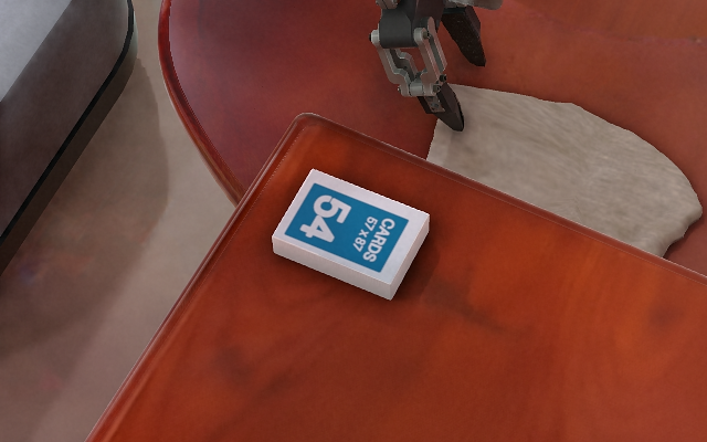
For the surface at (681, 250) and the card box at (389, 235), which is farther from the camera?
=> The surface at (681, 250)
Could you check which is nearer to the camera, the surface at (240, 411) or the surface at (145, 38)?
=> The surface at (240, 411)
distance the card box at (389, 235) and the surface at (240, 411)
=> 0.136 metres
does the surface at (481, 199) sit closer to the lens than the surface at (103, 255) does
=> Yes
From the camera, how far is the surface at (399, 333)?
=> 1.097 metres
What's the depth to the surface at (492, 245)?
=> 1.126 metres
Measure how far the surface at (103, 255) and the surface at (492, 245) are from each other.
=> 1.039 metres
